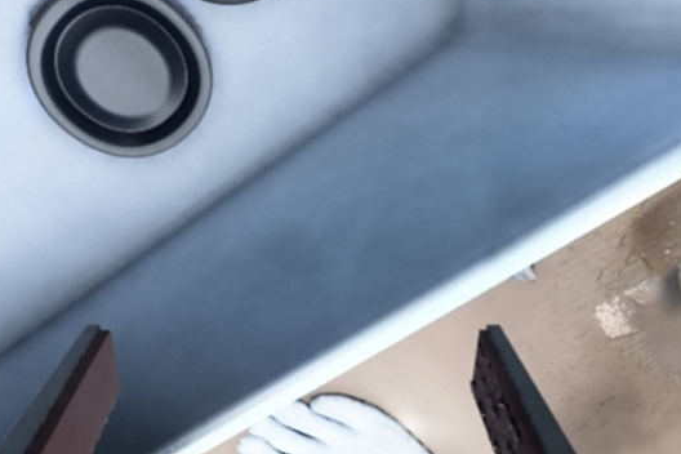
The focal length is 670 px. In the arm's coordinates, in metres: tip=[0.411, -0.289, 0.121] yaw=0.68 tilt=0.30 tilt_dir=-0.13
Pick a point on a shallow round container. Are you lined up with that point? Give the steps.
Shallow round container: at (108, 43)
Spot straight below the gripper: (233, 132)
Error right in the picture ~ -0.043 m
Error up in the picture ~ 0.041 m
Picture right, in the arm's axes = (cos(yaw), sin(yaw)) = (cos(0.68), sin(0.68)) = (0.778, 0.629)
Picture up, in the arm's axes = (-sin(yaw), cos(yaw)) = (-0.629, 0.778)
Move = error right * picture right + error up * picture up = -0.043 * (0.778, 0.629) + 0.041 * (-0.629, 0.778) = (-0.059, 0.005) m
New position = tip + move = (0.411, -0.289) + (-0.059, 0.005) = (0.352, -0.284) m
Distance to move = sqrt((-0.059)**2 + 0.005**2) = 0.059 m
Lined up (within 0.02 m)? 0.059 >= 0.02, so no
